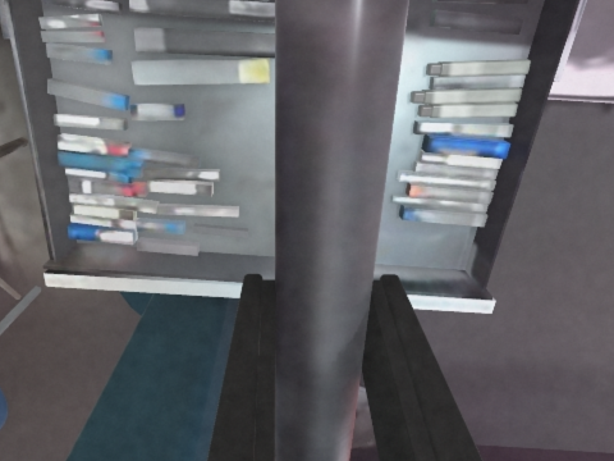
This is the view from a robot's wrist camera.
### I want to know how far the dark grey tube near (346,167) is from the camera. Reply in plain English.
The image puts the dark grey tube near (346,167) at a depth of 65 mm.

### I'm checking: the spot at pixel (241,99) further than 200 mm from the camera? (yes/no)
Yes

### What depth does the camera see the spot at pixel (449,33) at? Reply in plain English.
The camera sees the spot at pixel (449,33) at a depth of 451 mm.

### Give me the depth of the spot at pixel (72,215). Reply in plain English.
Seen from the camera, the spot at pixel (72,215) lies at a depth of 506 mm.

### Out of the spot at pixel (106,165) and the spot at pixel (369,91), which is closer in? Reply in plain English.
The spot at pixel (106,165) and the spot at pixel (369,91) differ in depth, and the closer of them is the spot at pixel (369,91).

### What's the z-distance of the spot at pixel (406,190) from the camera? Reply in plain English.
From the viewpoint of this photo, the spot at pixel (406,190) is 528 mm away.

